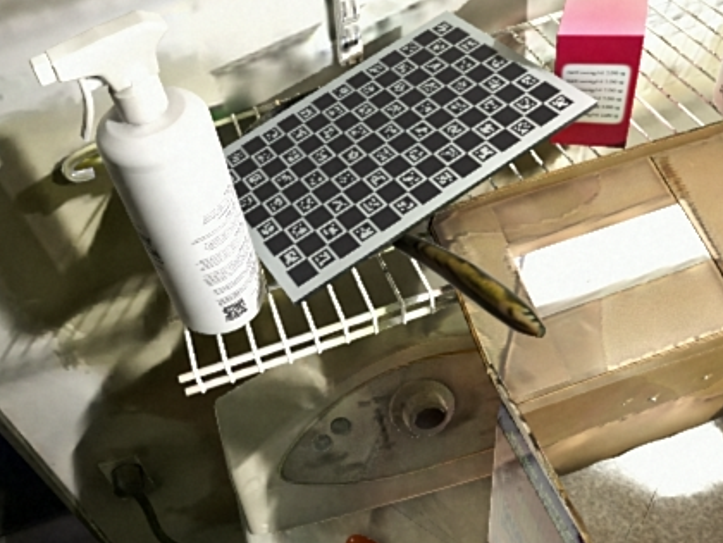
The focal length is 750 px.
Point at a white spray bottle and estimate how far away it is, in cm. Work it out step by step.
Position in the image: (205, 231)
Edge pixels: (138, 231), (235, 194)
Apparent span = √((235 - 138)² + (231 - 194)²) = 104 px
Actual span ≈ 7.6 cm
Distance = focal length × actual span / apparent span = 750 × 7.6 / 104 = 54.8 cm
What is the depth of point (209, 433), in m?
1.271
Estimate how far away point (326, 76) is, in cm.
84.1
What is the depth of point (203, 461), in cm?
132.7
